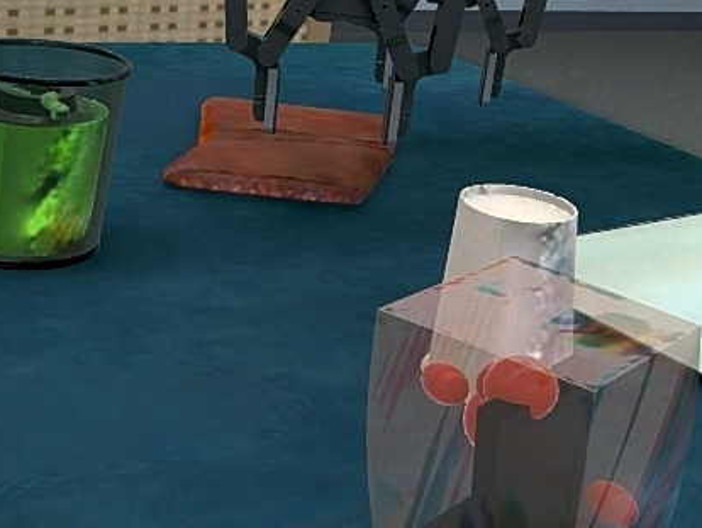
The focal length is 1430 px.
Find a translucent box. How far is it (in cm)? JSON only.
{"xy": [479, 386], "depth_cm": 45.7}
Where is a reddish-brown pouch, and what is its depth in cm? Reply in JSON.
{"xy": [270, 162], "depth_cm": 90.0}
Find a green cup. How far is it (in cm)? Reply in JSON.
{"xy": [36, 165], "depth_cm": 69.6}
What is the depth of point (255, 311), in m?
0.704
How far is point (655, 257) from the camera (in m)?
0.852
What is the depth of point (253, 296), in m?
0.722
